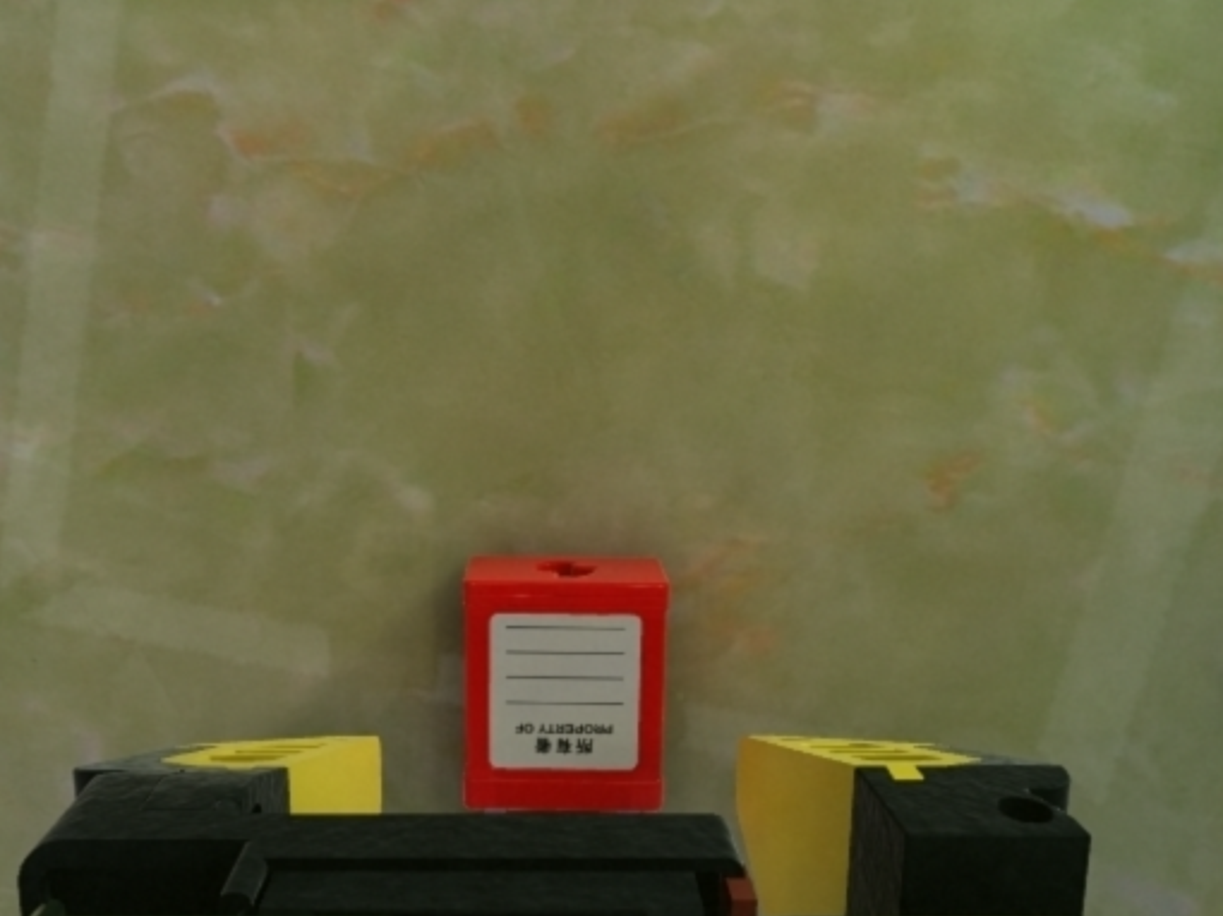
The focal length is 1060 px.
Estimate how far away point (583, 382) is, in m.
0.21
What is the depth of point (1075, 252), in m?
0.20
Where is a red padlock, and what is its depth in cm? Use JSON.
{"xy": [559, 730], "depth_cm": 20.0}
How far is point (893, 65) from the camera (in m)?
0.20
